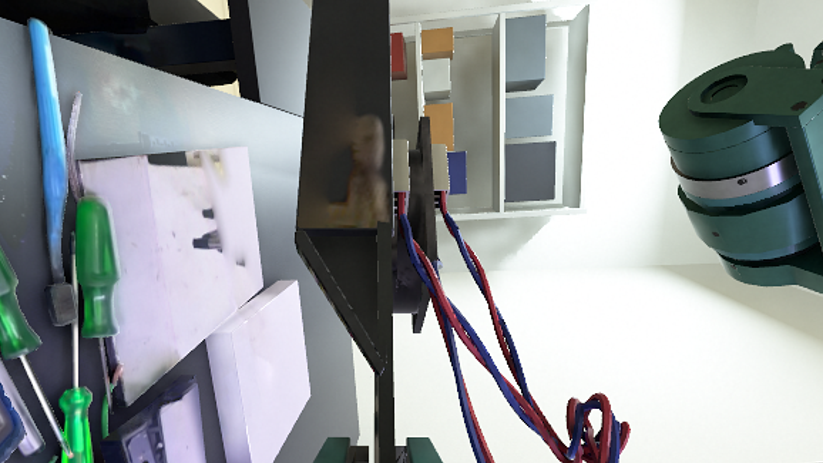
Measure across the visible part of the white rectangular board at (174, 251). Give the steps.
Real size ≈ 17.4 cm
Edge pixels: (160, 154), (189, 353)
Size in the image = √((189 − 160)² + (353 − 154)²) = 201 px
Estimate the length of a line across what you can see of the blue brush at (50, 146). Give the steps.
Real size ≈ 18.2 cm
Edge pixels: (42, 21), (62, 326)
Size in the image = √((62 − 42)² + (326 − 21)²) = 306 px
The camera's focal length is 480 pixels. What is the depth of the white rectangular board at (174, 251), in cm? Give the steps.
Depth = focal length × real size ÷ size in the image = 480 × 17.4 ÷ 201 = 41.6 cm
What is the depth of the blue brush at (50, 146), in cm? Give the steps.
Depth = focal length × real size ÷ size in the image = 480 × 18.2 ÷ 306 = 28.5 cm
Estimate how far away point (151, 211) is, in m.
0.39
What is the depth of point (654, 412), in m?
1.32
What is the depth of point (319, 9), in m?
0.09
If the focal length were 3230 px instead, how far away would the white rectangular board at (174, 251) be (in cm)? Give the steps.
Depth = focal length × real size ÷ size in the image = 3230 × 17.4 ÷ 201 = 279.6 cm
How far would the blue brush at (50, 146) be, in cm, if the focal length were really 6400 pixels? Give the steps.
Depth = focal length × real size ÷ size in the image = 6400 × 18.2 ÷ 306 = 380.7 cm
